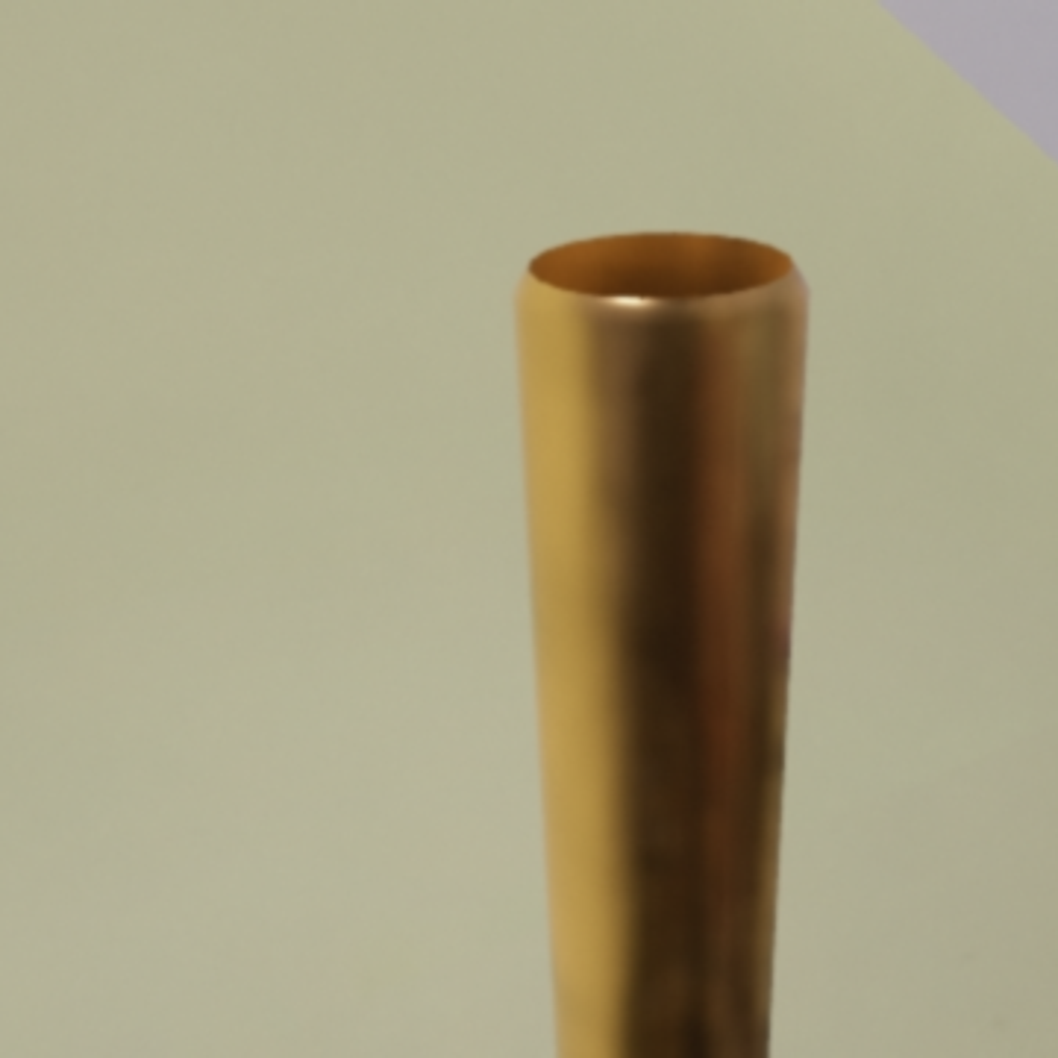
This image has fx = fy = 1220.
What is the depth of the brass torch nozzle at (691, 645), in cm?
5.7
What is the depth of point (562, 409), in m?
0.05
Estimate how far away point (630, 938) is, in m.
0.06
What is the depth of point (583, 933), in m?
0.06
